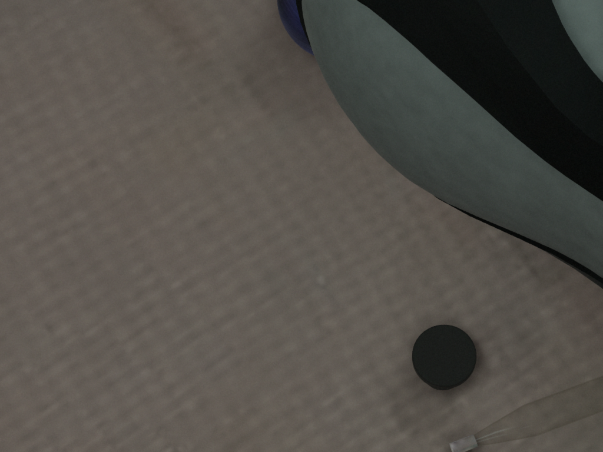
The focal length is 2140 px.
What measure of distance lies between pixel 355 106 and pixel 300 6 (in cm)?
2.9

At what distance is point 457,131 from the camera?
453 mm

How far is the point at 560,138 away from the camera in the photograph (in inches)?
16.92

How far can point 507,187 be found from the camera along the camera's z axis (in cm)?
45.5

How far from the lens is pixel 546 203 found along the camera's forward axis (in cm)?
44.8

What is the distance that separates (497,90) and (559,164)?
0.79 inches

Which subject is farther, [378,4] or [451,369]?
[451,369]

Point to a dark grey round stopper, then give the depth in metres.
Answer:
(449,358), 1.011 metres

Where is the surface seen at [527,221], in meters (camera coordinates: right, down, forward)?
(0.049, -0.001, 0.462)

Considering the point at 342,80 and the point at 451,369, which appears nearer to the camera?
the point at 342,80

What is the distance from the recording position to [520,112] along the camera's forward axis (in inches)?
17.17

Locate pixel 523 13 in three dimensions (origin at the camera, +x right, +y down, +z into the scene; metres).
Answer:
(0.045, -0.043, 0.436)

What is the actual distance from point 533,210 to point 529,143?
0.070 feet

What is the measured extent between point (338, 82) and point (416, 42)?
0.121 feet

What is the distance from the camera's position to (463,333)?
101.5 cm

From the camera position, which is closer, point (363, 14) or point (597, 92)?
point (597, 92)

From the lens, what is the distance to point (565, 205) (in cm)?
44.2

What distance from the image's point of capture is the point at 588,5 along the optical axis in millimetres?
437
